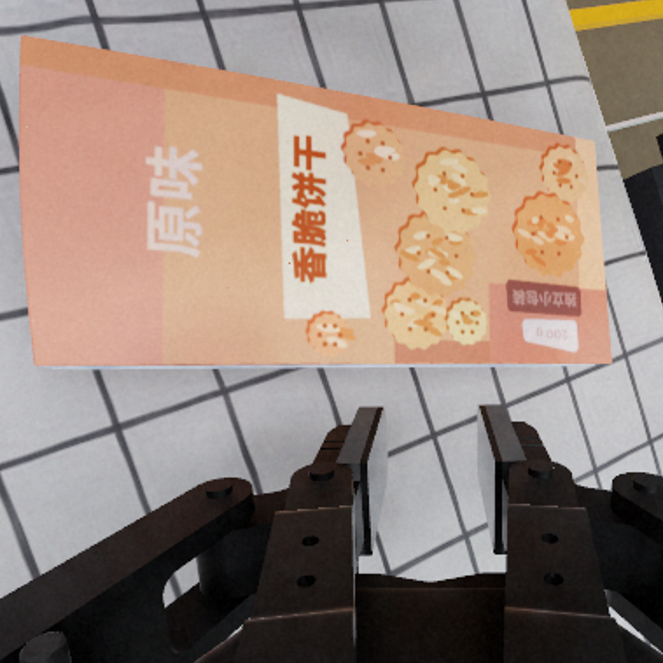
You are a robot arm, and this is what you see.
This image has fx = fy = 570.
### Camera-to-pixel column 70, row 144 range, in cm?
Approximately 18.1 cm

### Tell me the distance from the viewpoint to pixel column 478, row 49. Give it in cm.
Approximately 26.9 cm

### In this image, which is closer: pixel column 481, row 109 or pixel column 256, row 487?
Pixel column 256, row 487

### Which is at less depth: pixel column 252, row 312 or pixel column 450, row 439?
Pixel column 252, row 312

